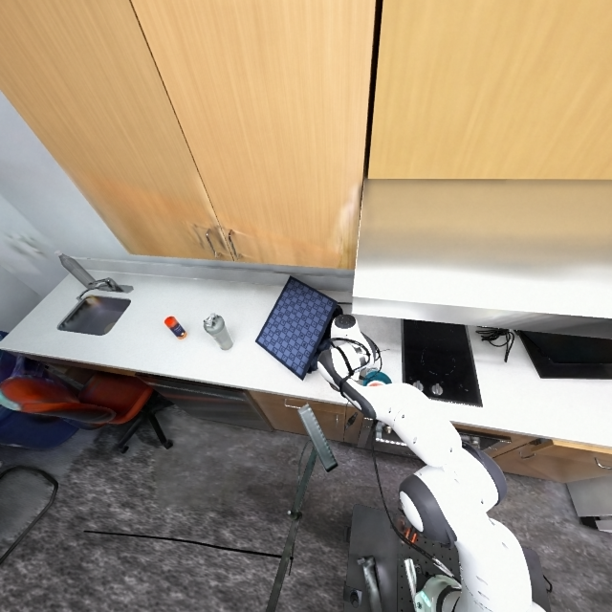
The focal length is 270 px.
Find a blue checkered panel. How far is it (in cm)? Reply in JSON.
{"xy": [286, 342], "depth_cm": 127.6}
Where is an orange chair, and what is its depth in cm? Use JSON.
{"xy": [110, 389], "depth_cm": 163.4}
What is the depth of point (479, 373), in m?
1.14
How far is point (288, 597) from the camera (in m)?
1.40
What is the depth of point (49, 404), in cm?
119.4
